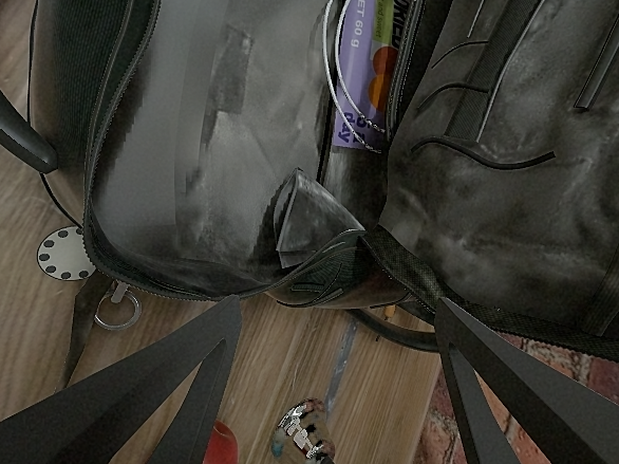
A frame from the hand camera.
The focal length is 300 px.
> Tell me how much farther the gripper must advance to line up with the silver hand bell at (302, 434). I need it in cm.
11.9cm
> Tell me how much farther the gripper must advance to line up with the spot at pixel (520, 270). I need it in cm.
4.0cm
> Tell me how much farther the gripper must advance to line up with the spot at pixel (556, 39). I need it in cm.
8.4cm
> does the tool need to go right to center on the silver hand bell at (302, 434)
nope
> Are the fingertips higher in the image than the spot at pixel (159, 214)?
nope
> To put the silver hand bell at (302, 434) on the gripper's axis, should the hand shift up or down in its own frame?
down
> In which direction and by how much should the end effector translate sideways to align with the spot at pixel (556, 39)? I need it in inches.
right 4.3in
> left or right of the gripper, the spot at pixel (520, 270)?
right
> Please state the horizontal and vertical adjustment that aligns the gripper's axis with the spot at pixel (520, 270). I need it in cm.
right 9.2cm, down 1.1cm
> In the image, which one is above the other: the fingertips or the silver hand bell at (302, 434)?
the fingertips
